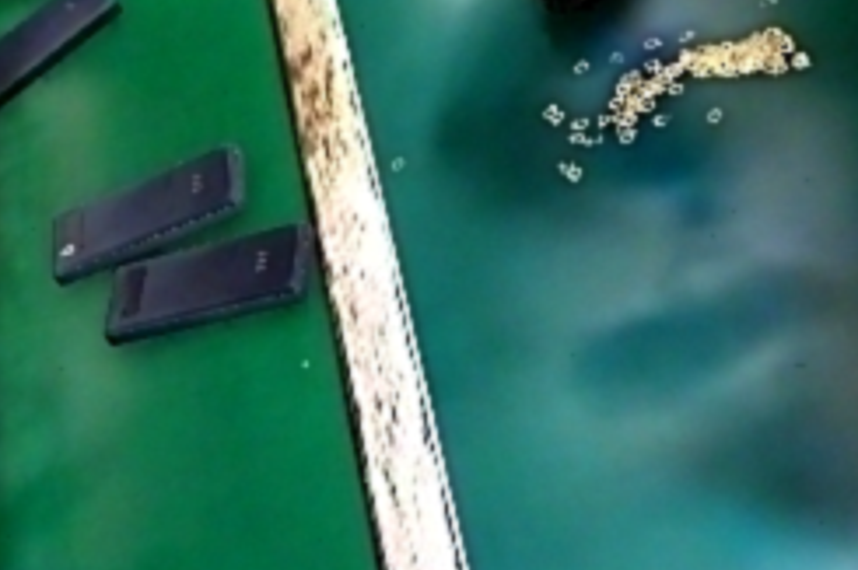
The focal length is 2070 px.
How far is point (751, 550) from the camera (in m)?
0.81
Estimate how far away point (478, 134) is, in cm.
102.7
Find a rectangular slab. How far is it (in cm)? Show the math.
Pixel: (152, 222)
Opposite edges: (53, 254), (244, 174)
Size in pixels = √((244 - 53)² + (254 - 174)²) = 207 px
True size ≈ 11.4 cm
Distance = focal length × true size / size in pixels = 2070 × 11.4 / 207 = 114.0 cm
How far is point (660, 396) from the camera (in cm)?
87.8
